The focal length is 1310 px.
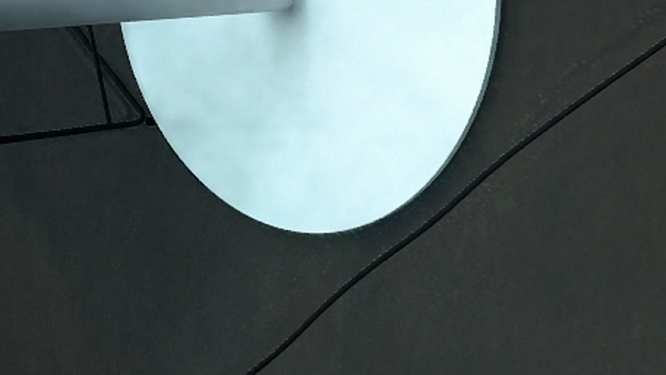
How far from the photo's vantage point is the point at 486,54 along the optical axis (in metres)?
1.379

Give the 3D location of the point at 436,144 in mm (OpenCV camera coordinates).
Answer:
(114, -48, 1440)

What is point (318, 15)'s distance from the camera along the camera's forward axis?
1.524 metres

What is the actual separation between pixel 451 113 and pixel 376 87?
106 mm

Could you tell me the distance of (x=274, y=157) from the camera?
5.271 feet

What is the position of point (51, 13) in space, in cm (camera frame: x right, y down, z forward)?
(-26.5, -16.5, 129.7)

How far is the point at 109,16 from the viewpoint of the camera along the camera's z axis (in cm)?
135.4

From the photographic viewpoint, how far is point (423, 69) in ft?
4.713

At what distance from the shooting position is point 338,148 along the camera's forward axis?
1.536 m

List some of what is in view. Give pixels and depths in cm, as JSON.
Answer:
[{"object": "round table", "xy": [261, 10], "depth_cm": 152.3}]

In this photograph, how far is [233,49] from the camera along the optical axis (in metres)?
1.623

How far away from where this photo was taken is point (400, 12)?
144.5 cm

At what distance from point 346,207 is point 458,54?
247mm
